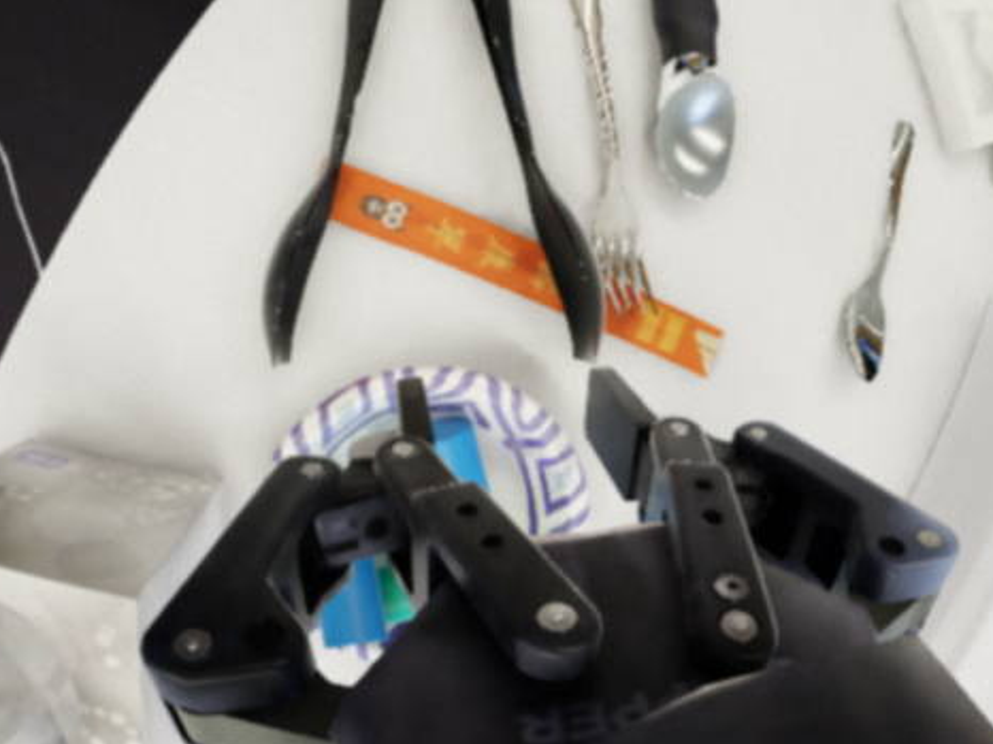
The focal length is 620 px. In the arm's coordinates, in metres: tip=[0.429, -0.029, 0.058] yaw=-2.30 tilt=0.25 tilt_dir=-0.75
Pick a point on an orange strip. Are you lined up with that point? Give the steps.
Orange strip: pixel (399, 203)
Where the gripper would land: (451, 347)
Error right in the picture ≈ -0.021 m
Error up in the picture ≈ 0.068 m
Picture right, in the arm's axes = (cos(yaw), sin(yaw)) = (cos(-2.30), sin(-2.30)) = (-0.666, -0.746)
Picture up, in the arm's axes = (-sin(yaw), cos(yaw)) = (0.746, -0.666)
Move = error right × picture right + error up × picture up = -0.021 × (-0.666, -0.746) + 0.068 × (0.746, -0.666) = (0.065, -0.030) m
Target = tip + move = (0.429, -0.029) + (0.065, -0.030) = (0.494, -0.059) m
Distance to move = √(0.065² + (-0.030)²) = 0.072 m
Lined up (within 0.02 m)? 0.072 ≥ 0.02, so no
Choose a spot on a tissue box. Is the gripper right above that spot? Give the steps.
Tissue box: pixel (52, 529)
Where the gripper would land: (451, 347)
Error right in the picture ≈ -0.161 m
Error up in the picture ≈ -0.049 m
Picture right, in the arm's axes = (cos(yaw), sin(yaw)) = (cos(-2.30), sin(-2.30)) = (-0.666, -0.746)
Picture up, in the arm's axes = (-sin(yaw), cos(yaw)) = (0.746, -0.666)
Move = error right × picture right + error up × picture up = -0.161 × (-0.666, -0.746) + (-0.049) × (0.746, -0.666) = (0.071, 0.153) m
Target = tip + move = (0.429, -0.029) + (0.071, 0.153) = (0.500, 0.124) m
Distance to move = √(0.071² + 0.153²) = 0.169 m
Lined up (within 0.02 m)? 0.169 ≥ 0.02, so no
